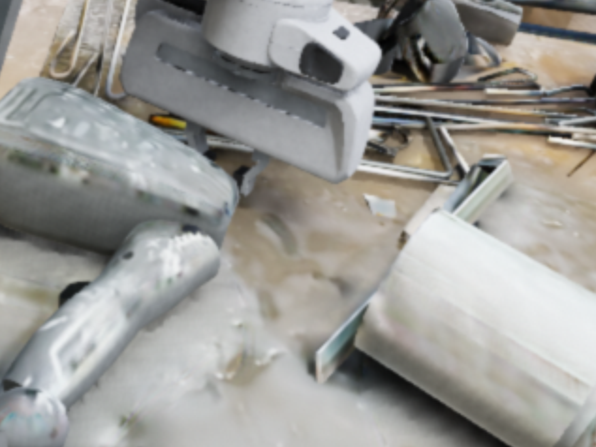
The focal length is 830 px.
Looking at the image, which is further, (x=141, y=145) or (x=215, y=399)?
(x=141, y=145)

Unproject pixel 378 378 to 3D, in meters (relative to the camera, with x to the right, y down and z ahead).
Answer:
(0.054, 0.105, 0.576)

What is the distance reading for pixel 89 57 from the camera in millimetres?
794

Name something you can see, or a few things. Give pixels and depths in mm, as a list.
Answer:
- grey housing (126,200): 555 mm

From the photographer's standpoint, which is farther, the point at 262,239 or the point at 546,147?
the point at 546,147

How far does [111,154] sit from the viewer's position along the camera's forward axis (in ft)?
1.825

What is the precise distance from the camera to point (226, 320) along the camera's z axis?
0.584 metres

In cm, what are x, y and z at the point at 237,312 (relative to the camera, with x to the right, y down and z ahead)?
(-4.3, 6.3, 59.2)

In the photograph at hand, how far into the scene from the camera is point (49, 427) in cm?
43.4

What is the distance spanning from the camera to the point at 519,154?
843 millimetres

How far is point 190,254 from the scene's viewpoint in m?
0.551

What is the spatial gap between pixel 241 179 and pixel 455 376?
0.786 feet

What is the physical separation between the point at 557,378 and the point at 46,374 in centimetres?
28.9

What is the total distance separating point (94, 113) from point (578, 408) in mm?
363

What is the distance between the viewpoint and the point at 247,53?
22.70 inches

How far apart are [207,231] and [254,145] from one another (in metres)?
0.097

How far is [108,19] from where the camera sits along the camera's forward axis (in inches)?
33.88

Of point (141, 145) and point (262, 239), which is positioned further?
point (262, 239)
